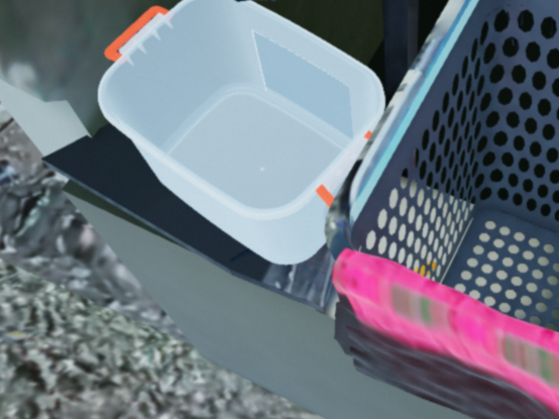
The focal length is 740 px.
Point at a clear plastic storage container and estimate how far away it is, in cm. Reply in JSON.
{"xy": [224, 89], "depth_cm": 105.3}
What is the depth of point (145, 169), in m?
1.012
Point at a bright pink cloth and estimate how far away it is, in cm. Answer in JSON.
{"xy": [438, 358], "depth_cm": 56.9}
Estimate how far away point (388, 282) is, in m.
0.494
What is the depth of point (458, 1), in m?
0.603
